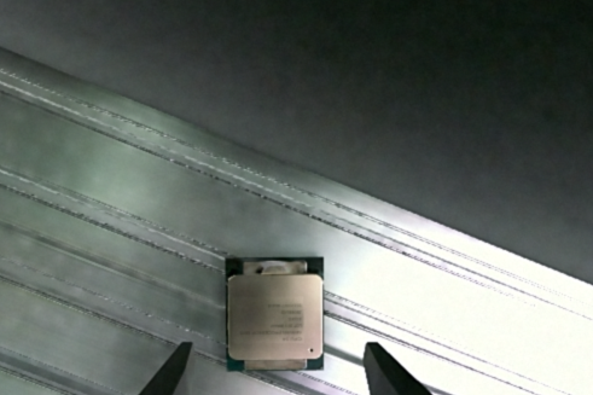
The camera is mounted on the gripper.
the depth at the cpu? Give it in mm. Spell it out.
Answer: One hundred fifty-six millimetres.
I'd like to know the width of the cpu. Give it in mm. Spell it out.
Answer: Forty-four millimetres.
